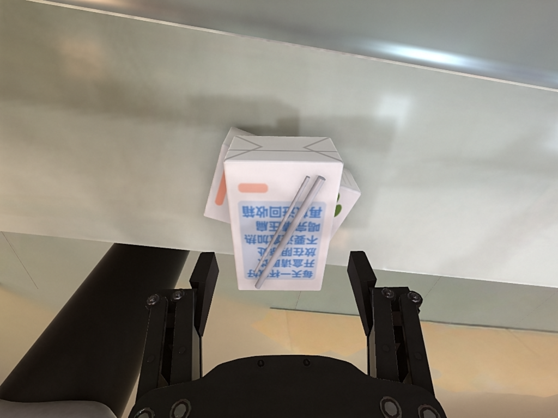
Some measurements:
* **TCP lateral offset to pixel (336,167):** Right 1.1 inches.
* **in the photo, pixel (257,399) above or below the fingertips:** Below.
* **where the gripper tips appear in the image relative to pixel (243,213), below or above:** Below.
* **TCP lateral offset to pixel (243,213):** Left 0.9 inches.
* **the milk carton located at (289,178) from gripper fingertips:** 1.8 inches.
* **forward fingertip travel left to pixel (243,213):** 0.9 inches.
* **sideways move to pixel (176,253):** Left 7.5 inches.
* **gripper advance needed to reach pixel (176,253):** 9.1 inches.
